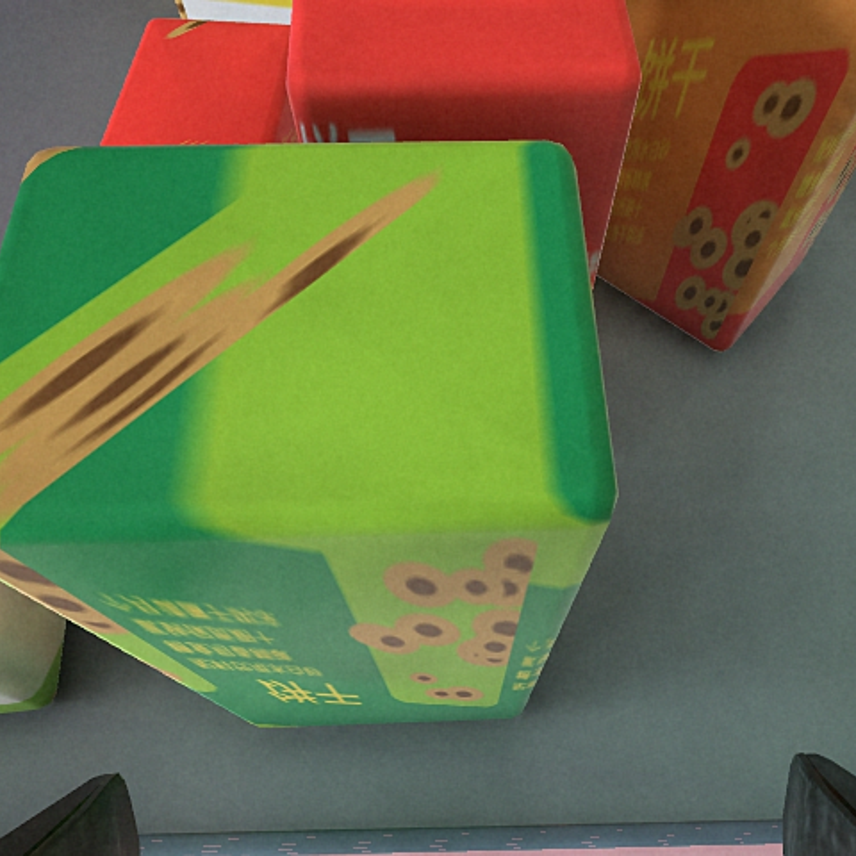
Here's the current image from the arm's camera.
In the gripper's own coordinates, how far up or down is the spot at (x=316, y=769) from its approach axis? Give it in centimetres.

4.0 centimeters down.

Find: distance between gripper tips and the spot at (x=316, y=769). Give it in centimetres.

About 7.1 centimeters.

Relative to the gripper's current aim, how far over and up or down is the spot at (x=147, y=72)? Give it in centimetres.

6.7 centimeters left; 8.9 centimeters up.

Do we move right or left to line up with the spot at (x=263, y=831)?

Left.

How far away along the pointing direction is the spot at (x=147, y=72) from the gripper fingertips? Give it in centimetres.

About 11.8 centimeters.

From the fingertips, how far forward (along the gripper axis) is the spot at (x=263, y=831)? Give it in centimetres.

About 4.2 centimeters.

